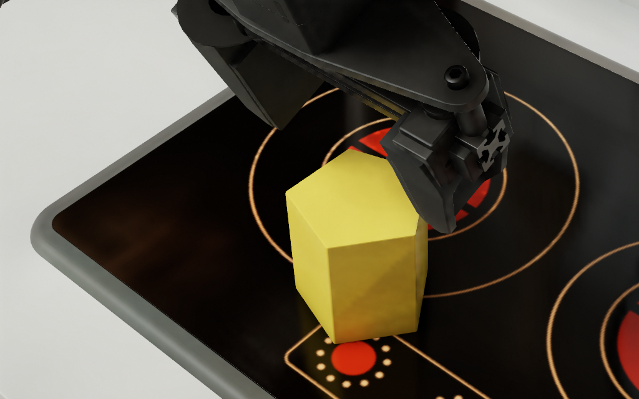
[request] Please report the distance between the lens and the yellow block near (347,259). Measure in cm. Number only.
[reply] 34.2
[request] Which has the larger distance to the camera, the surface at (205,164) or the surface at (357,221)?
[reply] surface at (205,164)
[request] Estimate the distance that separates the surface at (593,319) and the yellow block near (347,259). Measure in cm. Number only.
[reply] 7.9
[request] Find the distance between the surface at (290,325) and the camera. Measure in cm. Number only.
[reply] 37.2
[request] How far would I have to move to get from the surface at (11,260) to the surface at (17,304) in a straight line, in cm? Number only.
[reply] 2.0
